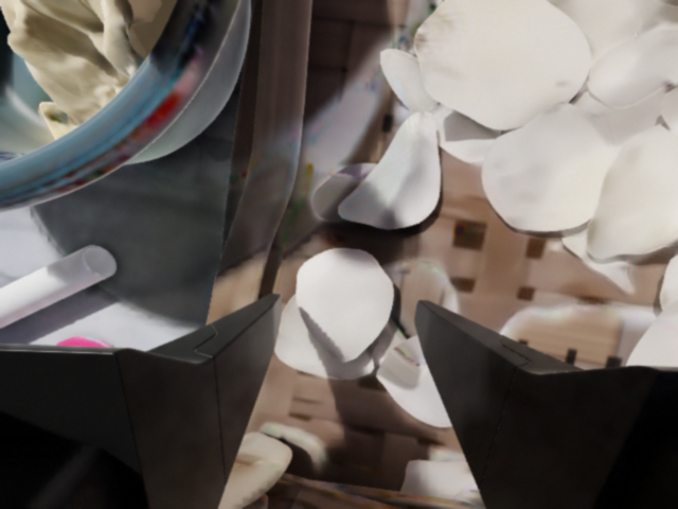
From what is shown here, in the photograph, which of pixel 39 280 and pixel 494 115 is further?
pixel 39 280

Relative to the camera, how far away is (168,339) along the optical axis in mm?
170

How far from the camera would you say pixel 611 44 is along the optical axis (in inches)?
4.47

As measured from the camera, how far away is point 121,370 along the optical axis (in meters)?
0.034

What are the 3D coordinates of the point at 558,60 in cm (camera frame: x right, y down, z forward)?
(8.7, -7.6, 10.8)

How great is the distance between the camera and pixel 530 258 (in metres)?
0.124

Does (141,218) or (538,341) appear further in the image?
(141,218)

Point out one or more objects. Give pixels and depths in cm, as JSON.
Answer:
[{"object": "thin white disc", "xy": [358, 313], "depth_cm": 11.8}, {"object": "white rolling pin", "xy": [37, 290], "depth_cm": 15.0}]

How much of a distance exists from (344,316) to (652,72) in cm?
16.0

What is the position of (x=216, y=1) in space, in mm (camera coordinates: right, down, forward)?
(-33, -67, 73)

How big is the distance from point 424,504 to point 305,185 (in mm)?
148

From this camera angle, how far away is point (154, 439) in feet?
0.133

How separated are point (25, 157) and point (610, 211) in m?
0.202

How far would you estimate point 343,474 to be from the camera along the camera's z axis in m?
0.132

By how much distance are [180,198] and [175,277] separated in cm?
4.7

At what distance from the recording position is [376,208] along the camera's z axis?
120 mm

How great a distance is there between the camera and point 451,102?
108 millimetres

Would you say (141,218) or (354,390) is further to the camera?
(141,218)
